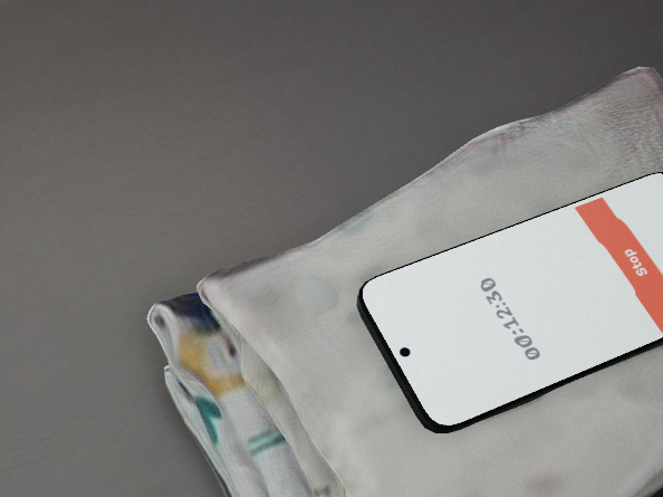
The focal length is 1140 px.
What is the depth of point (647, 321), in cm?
45.6
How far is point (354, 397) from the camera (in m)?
0.444
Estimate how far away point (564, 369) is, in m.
0.442
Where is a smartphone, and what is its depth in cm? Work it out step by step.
Location: (491, 307)
Edge pixels: (505, 228), (564, 385)
Size in the image = sqrt((564 - 505)^2 + (385 - 228)^2) = 168 px
Real size ≈ 7.1 cm
Depth = focal length * real size / size in the image = 1140 * 7.1 / 168 = 48.2 cm
